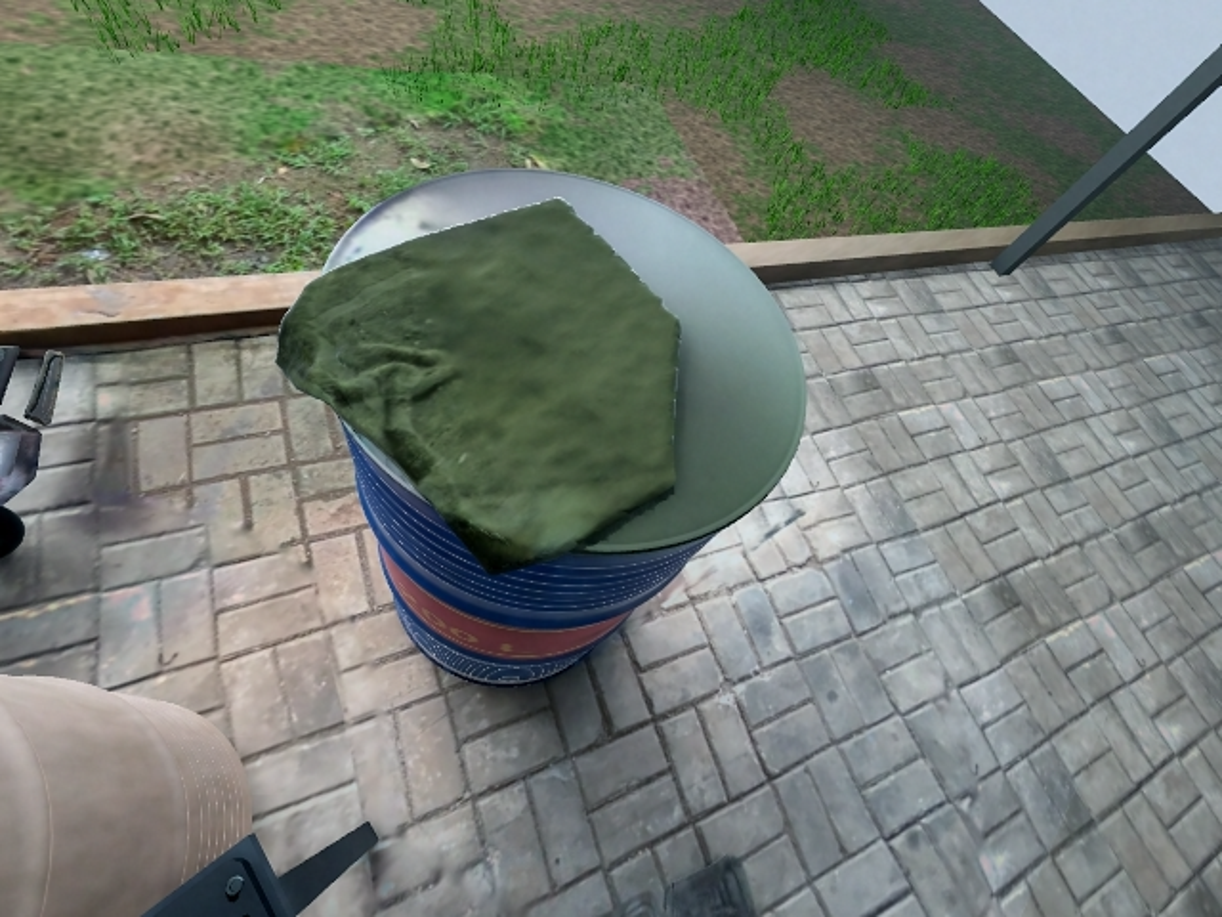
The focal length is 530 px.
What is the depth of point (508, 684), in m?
1.189
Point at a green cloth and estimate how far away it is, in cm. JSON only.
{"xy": [569, 419], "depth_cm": 50.9}
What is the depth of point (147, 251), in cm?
154.1
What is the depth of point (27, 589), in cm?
106.7
